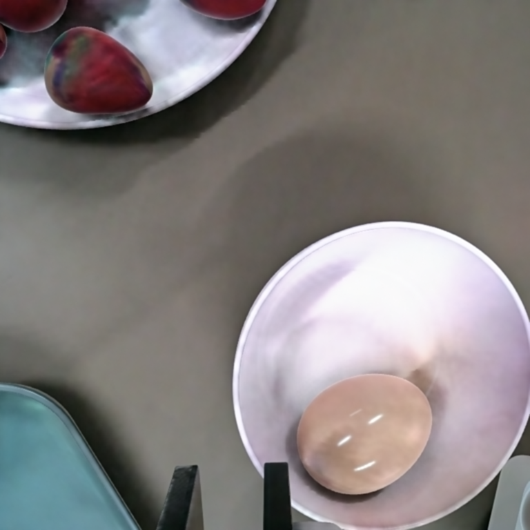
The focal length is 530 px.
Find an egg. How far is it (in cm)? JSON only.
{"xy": [346, 438], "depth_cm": 19.8}
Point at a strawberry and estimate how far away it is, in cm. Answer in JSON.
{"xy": [112, 76], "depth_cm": 18.1}
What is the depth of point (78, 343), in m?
0.227
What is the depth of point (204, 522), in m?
0.242
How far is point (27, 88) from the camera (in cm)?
20.9
